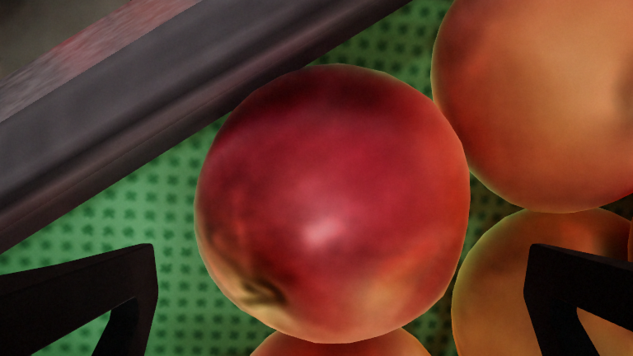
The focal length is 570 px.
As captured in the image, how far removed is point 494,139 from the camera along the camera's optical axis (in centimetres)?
15.3

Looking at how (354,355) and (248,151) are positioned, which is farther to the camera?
(354,355)

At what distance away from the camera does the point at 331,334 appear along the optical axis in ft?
0.494

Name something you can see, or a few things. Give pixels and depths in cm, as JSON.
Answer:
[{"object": "red apple", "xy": [376, 180], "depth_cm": 13.2}]

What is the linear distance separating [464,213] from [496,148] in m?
0.021

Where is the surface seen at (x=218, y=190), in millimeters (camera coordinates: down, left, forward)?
(3, 24, 138)

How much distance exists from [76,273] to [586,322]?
0.128 metres

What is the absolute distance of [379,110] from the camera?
13.5 cm

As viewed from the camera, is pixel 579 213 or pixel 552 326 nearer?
pixel 552 326

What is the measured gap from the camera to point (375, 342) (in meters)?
0.172

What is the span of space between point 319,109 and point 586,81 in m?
0.064

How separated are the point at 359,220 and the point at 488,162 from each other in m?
0.049

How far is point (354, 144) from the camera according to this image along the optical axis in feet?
0.432

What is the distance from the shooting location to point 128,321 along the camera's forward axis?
0.396 ft

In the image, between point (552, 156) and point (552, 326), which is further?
point (552, 156)

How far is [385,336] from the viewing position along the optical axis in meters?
0.176

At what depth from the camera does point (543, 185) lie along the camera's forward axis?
6.03 inches

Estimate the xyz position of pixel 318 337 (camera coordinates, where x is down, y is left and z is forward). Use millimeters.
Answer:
(43, -1, 153)
